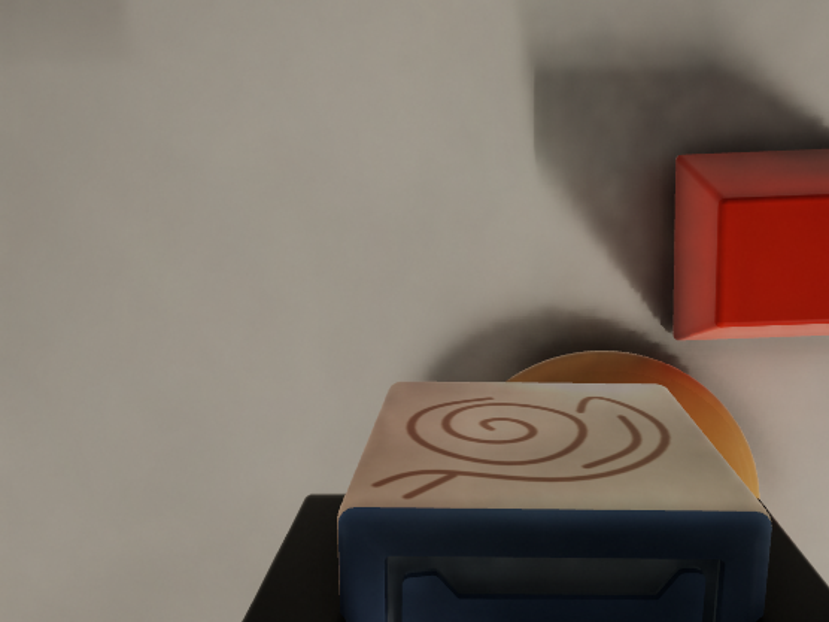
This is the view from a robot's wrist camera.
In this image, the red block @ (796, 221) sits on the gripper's right.
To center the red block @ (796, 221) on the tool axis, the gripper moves 2.1 in to the right and 1.2 in up.
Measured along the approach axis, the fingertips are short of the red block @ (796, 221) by 2.7 in.
